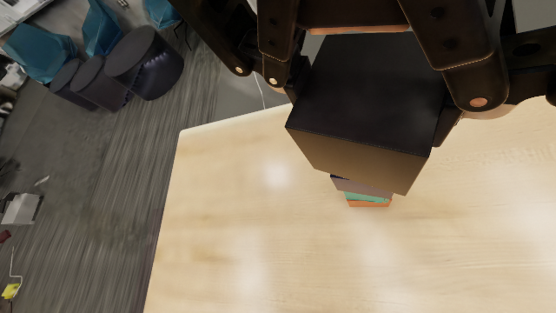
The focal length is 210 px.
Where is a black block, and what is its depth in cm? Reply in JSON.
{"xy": [373, 82], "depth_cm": 10.1}
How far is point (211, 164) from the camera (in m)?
0.419
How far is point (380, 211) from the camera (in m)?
0.279
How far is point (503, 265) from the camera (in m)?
0.219
